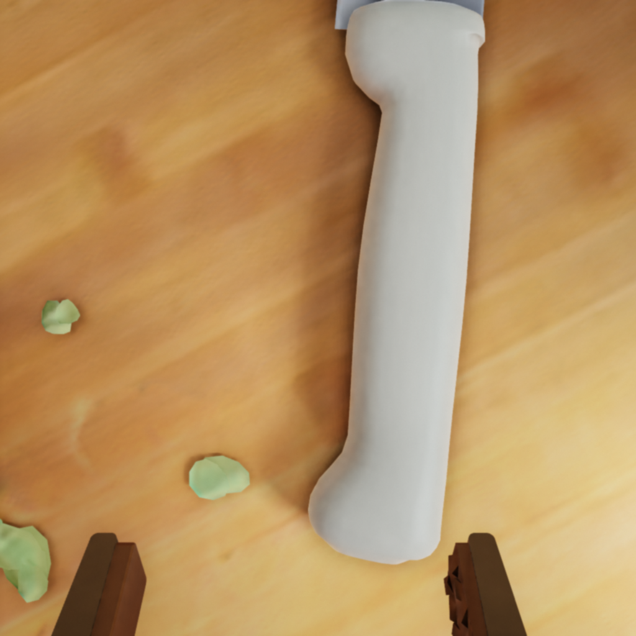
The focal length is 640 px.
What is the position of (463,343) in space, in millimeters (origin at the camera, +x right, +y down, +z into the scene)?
(37, 7, 163)

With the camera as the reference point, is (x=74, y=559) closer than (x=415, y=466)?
No

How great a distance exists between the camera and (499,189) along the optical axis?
164 millimetres

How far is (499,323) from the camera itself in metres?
0.163

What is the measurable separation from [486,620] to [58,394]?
0.120m

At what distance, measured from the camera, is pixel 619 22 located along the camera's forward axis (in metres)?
0.165

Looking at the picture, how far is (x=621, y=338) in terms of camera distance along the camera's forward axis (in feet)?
0.531

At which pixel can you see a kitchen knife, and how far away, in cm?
(383, 464), 14.4 cm

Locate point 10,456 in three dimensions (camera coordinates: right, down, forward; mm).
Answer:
(-80, 36, 167)

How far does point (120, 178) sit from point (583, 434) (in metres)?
0.135

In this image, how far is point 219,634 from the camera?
163 millimetres

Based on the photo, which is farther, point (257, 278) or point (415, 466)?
point (257, 278)

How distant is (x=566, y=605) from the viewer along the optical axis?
0.160 metres

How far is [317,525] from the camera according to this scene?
0.148 meters

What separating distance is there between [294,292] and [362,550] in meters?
0.064

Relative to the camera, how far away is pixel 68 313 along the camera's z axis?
16.6cm

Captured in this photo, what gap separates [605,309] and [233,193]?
0.325 ft
